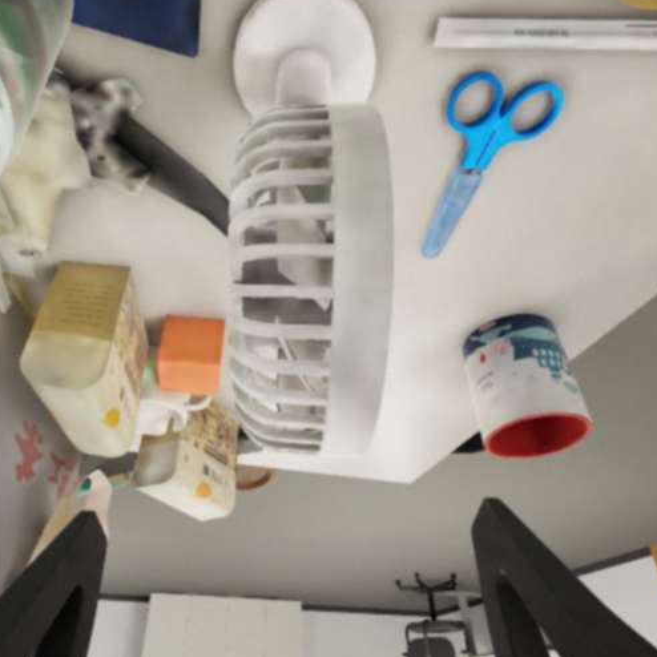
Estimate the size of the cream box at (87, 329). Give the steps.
True size ≈ 13.3 cm
Endpoints: (72, 442), (96, 263)
Size in pixels = √((96 − 72)² + (442 − 263)²) = 181 px
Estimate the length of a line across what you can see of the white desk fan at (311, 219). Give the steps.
True size ≈ 3.7 cm
Endpoints: (230, 219), (393, 219)
Size in pixels = 393 − 230 = 163 px
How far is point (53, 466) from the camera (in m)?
0.380
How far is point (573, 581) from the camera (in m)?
0.085
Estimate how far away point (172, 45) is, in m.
0.244
